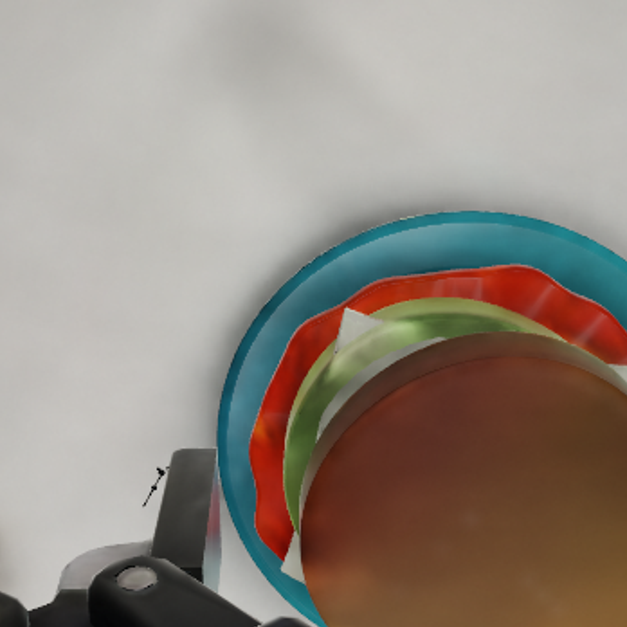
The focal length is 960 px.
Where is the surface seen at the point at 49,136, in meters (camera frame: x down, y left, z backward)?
(-0.036, 0.054, -0.197)

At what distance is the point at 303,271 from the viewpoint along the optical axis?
19.4 cm

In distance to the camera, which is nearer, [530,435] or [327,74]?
[530,435]

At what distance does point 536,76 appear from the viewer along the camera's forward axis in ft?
0.645

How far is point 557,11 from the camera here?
195 mm

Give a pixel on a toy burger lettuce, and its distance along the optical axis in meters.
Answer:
(308, 402), 0.172 meters

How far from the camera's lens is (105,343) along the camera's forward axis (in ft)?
0.668

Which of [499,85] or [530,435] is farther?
[499,85]

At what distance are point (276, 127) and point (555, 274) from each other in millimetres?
63

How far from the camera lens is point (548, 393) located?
161mm

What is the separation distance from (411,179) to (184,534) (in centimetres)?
9.9

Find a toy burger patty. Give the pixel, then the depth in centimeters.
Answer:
(505, 555), 16.9 centimeters

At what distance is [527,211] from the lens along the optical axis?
0.659 ft

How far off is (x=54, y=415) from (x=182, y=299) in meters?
0.038

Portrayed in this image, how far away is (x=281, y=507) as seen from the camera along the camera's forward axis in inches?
7.50

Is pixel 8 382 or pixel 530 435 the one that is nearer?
pixel 530 435

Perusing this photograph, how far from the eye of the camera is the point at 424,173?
199mm

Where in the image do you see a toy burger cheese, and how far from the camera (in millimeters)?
(366, 375), 170 millimeters

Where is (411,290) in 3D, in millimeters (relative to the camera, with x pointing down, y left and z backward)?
(-4, -18, -179)
